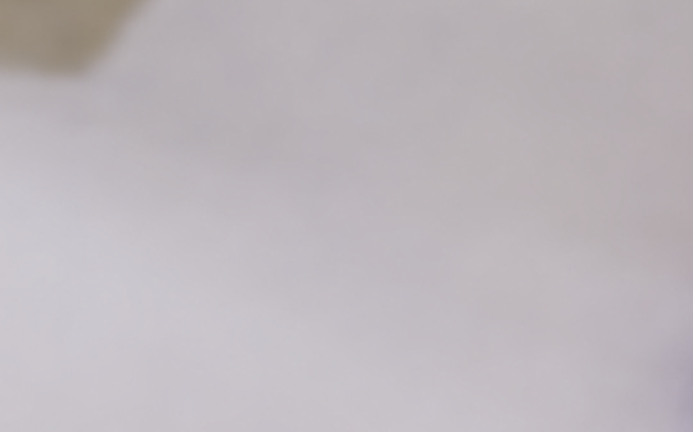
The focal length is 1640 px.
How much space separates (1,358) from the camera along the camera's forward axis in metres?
0.444

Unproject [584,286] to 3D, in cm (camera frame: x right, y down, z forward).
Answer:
(6.3, 1.9, 44.0)

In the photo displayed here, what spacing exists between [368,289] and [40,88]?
10.2cm

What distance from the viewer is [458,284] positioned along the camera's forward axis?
0.437m

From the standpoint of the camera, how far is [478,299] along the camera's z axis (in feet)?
1.444

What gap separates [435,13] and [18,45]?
0.101m

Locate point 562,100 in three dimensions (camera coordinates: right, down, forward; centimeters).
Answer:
(5.3, -2.9, 41.0)

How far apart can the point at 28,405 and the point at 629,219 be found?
171 mm

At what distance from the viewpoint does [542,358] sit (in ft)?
1.481

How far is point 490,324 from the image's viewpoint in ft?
1.459

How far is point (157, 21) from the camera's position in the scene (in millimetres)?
394

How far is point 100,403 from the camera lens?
0.453m

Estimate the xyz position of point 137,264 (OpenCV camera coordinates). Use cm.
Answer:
(-5.5, 1.3, 43.0)

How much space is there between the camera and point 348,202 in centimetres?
42.3

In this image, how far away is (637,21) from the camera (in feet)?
1.312
